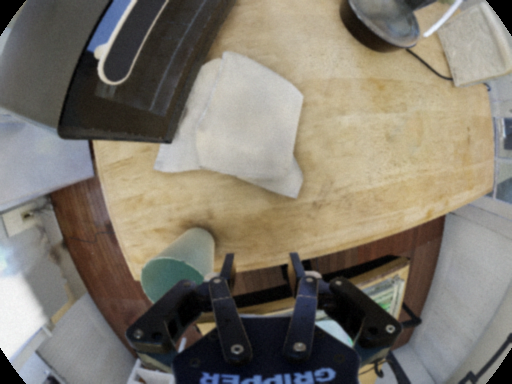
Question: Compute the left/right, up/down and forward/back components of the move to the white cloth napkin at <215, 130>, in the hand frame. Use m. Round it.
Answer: left 0.06 m, then up 0.12 m, then forward 0.13 m

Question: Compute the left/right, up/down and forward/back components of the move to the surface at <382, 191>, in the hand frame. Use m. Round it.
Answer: right 0.22 m, then up 0.03 m, then forward 0.16 m

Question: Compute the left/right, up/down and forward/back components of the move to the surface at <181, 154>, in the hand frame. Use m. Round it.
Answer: left 0.12 m, then up 0.09 m, then forward 0.14 m

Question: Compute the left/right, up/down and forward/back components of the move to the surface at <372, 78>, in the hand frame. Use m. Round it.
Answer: right 0.20 m, then up 0.23 m, then forward 0.16 m

